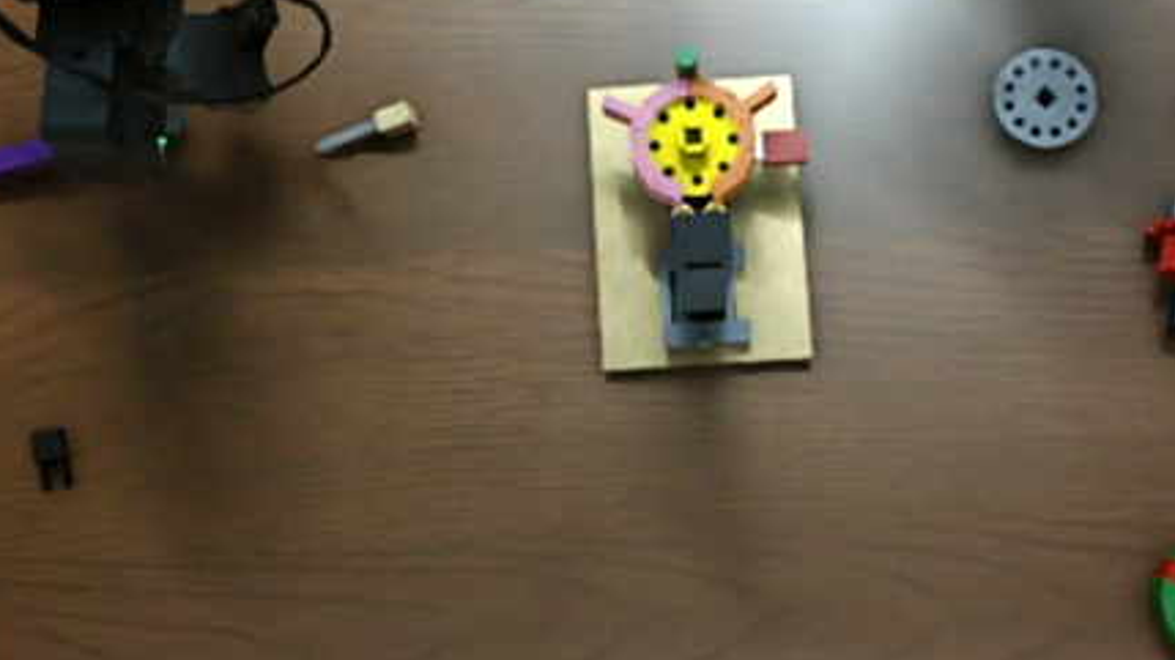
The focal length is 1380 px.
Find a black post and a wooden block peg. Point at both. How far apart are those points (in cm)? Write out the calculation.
Black post: pixel (697, 231), depth ≈ 72.3 cm
Wooden block peg: pixel (395, 124), depth ≈ 95.6 cm
Gap in the image plane ≈ 21.2 cm
Depth gap = 95.6 - 72.3 = 23.3 cm
Straight-line distance = sqrt(gap in the image plane^2 + depth gap^2) = sqrt(21.2^2 + 23.3^2) = 31.5 cm
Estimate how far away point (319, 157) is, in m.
0.978
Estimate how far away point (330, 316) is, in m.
0.958
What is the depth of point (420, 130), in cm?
97.7
